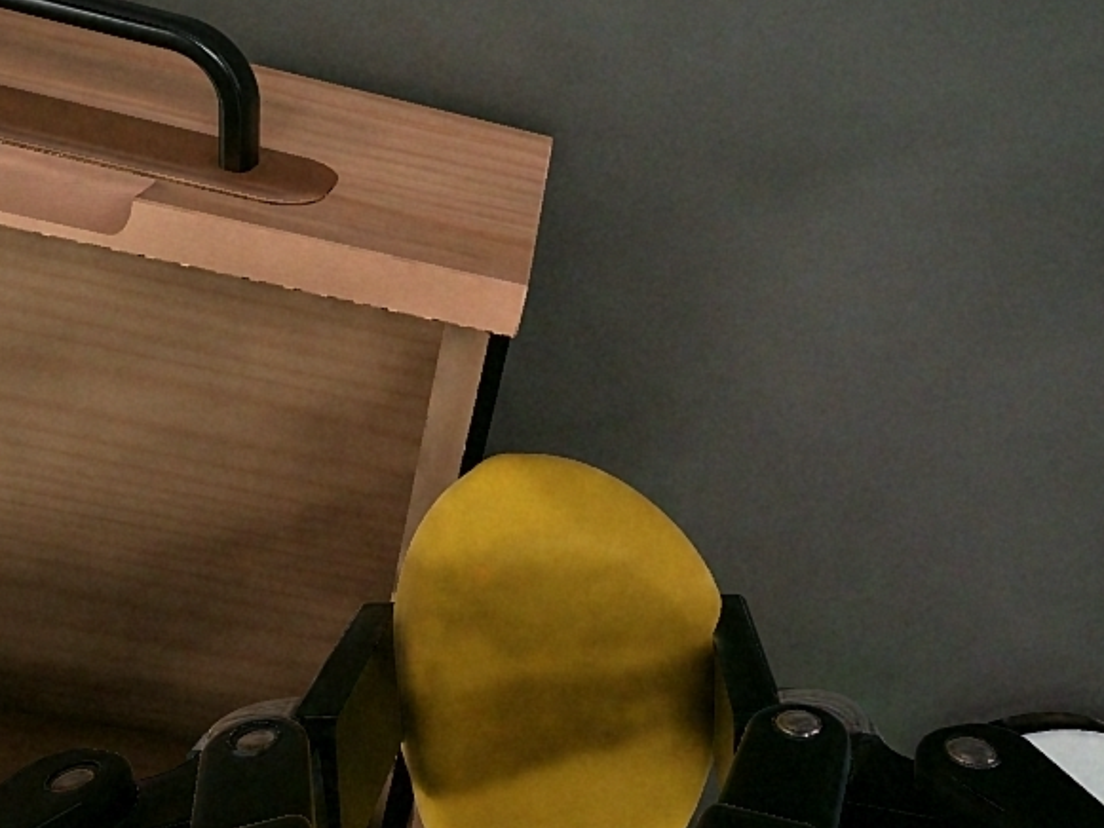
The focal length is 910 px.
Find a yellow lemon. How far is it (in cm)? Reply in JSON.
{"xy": [508, 604], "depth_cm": 12.6}
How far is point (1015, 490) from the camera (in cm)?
44.1
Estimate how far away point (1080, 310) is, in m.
0.399
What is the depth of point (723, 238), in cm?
38.1
